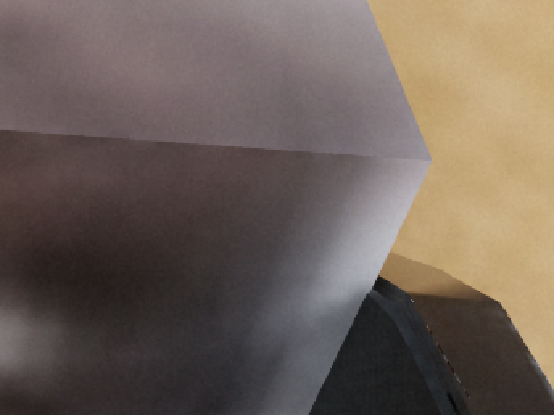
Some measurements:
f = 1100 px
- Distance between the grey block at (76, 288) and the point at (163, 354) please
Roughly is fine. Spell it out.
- One centimetre.
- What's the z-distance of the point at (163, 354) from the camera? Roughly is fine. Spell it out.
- Nine centimetres.
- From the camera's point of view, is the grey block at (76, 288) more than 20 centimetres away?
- No.
